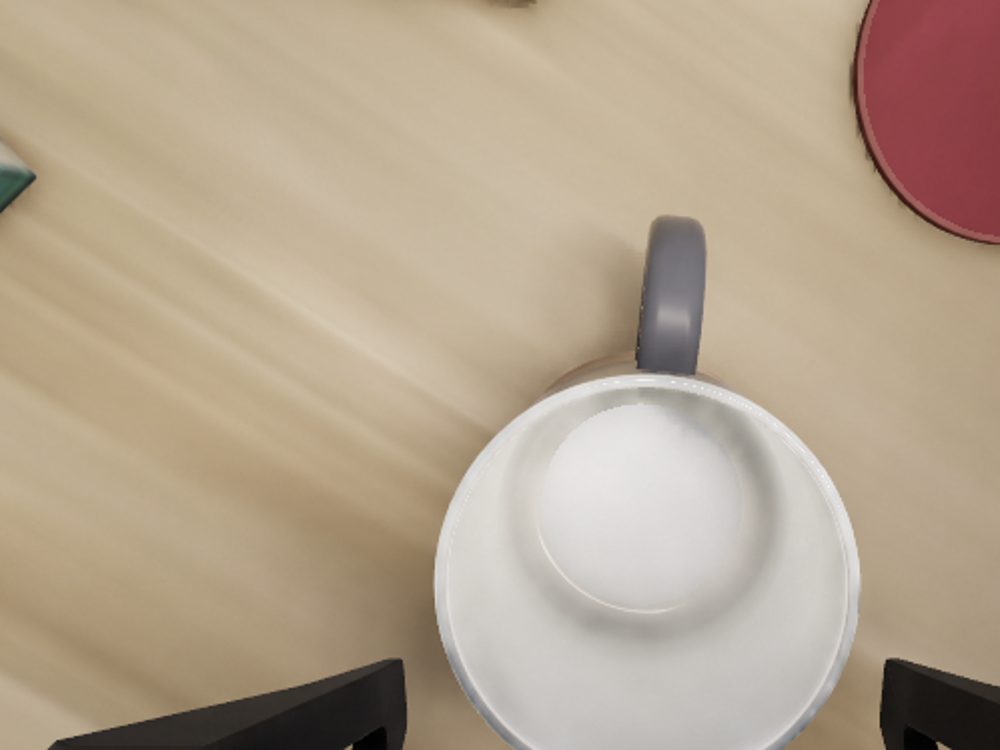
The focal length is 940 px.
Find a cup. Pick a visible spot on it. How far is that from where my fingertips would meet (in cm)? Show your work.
Where the fingertips would meet: at (643, 690), depth ≈ 17.7 cm
Cup: at (668, 618), depth ≈ 26.1 cm
Ahead = object depth - fingertip depth = 26.1 - 17.7 = 8.4 cm
Right of the fingertips ≈ 0.8 cm
Down from the fingertips ≈ 0.0 cm
Straight-line distance = sqrt(ahead^2 + right^2 + down^2) = sqrt(8.4^2 + 0.8^2 + 0.0^2) = 8.4 cm
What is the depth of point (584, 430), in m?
0.254
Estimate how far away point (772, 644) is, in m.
0.216
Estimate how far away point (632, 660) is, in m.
0.246
